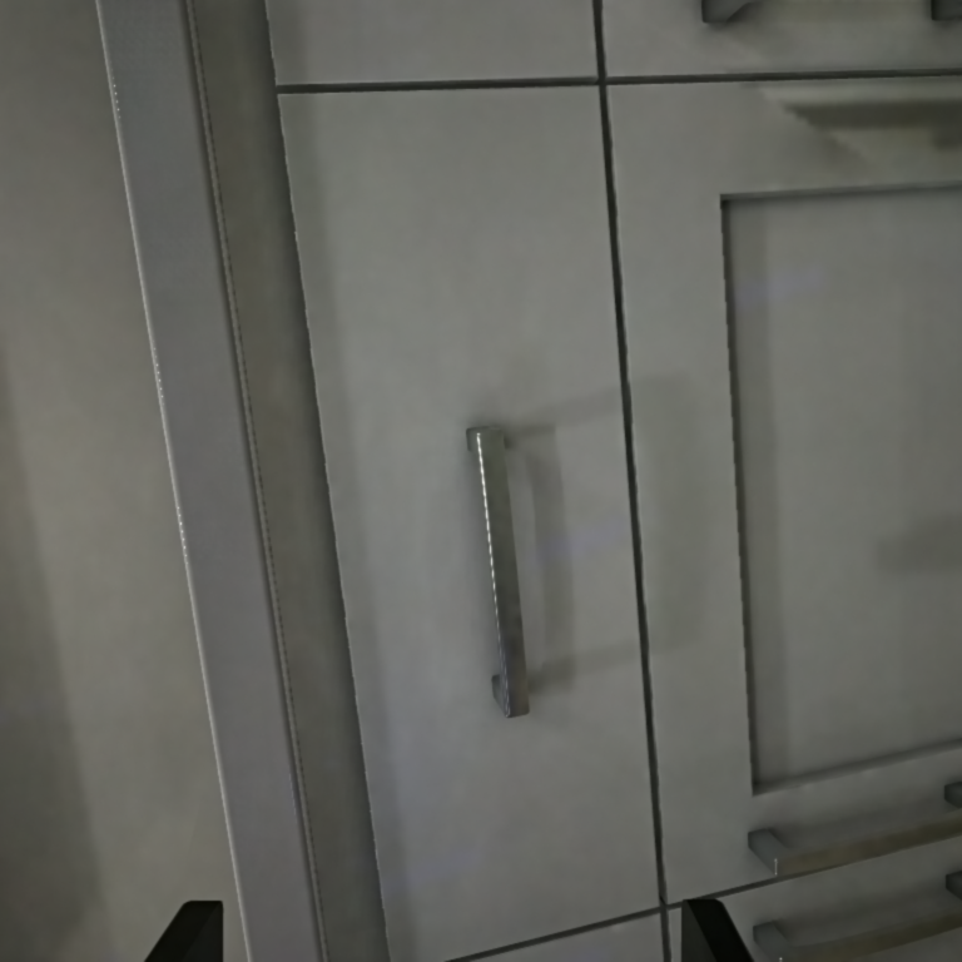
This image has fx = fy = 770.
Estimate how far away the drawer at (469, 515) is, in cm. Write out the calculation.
Real span ~ 47.0 cm
Edge pixels: (438, 90), (501, 946)
Apparent span = sqrt((501 - 438)**2 + (946 - 90)**2) = 858 px
Distance = focal length * real span / apparent span = 770 * 47.0 / 858 = 42.2 cm
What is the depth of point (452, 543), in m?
0.41
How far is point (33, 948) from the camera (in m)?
1.01
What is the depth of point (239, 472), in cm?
37.1
